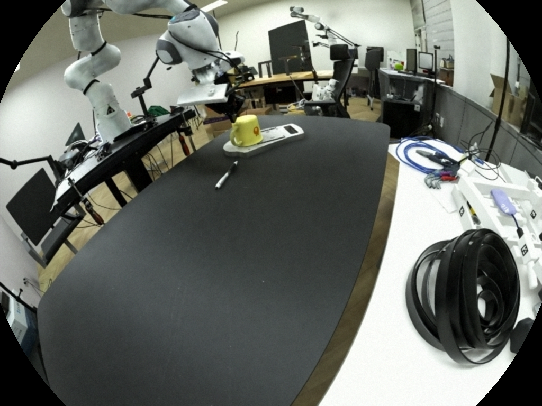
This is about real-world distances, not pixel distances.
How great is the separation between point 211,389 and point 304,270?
222 millimetres

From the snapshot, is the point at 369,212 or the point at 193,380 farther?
the point at 369,212

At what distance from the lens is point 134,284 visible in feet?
1.015

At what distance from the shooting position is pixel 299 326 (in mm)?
224

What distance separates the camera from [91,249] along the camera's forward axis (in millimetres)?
412

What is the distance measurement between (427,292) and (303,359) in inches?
7.54

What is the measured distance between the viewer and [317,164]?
509 mm

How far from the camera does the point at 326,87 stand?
1.517 m

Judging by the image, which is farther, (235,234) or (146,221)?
(146,221)

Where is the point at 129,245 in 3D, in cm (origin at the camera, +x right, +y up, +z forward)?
(-34.8, -10.5, 39.8)

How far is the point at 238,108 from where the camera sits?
1.649 ft

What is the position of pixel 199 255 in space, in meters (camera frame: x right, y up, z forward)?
(-0.132, -0.098, 0.346)

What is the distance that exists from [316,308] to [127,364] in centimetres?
31.9

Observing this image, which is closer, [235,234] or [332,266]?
[332,266]

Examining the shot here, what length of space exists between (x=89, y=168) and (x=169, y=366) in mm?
663

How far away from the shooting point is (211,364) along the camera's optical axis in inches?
7.65

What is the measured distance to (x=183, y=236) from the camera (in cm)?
39.2
